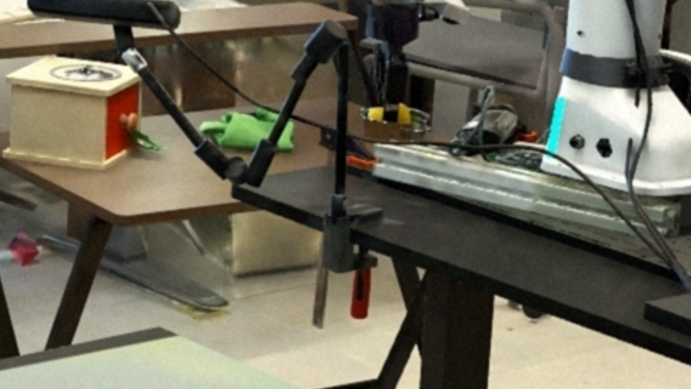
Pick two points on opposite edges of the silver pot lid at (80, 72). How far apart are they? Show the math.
Real span ≈ 9.8 cm
Edge pixels: (48, 72), (121, 72)
Apparent span = 121 - 48 = 73 px
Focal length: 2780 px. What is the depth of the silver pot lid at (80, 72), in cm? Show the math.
Distance from the camera = focal length · real span / apparent span = 2780 · 9.8 / 73 = 373.2 cm
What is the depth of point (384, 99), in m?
3.882
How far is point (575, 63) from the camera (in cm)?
323.8
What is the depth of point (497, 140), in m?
3.416
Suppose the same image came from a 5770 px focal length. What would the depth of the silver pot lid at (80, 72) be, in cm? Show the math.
Distance from the camera = focal length · real span / apparent span = 5770 · 9.8 / 73 = 774.6 cm
